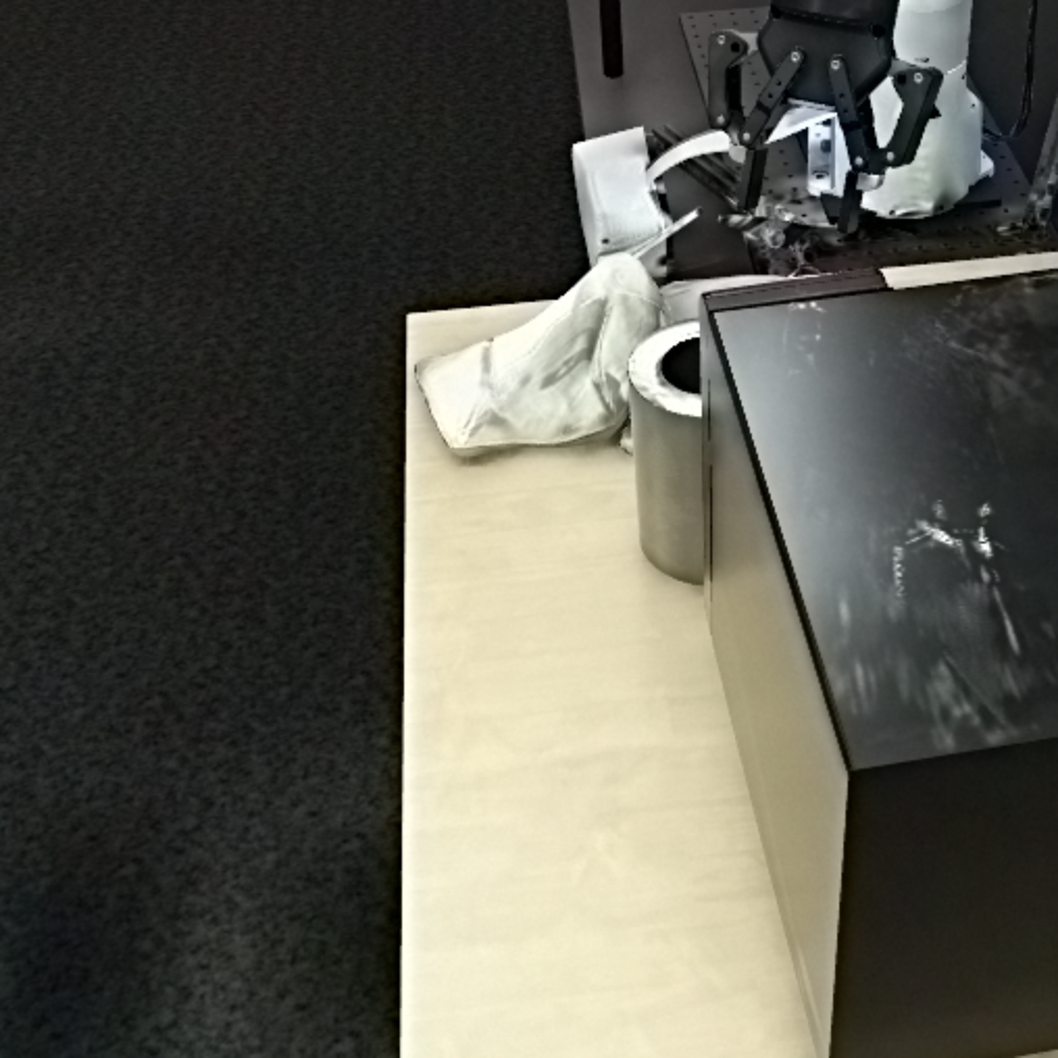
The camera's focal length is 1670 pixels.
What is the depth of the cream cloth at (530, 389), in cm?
131.9
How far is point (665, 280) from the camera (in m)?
1.61
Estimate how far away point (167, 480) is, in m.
2.54
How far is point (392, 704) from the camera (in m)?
2.20
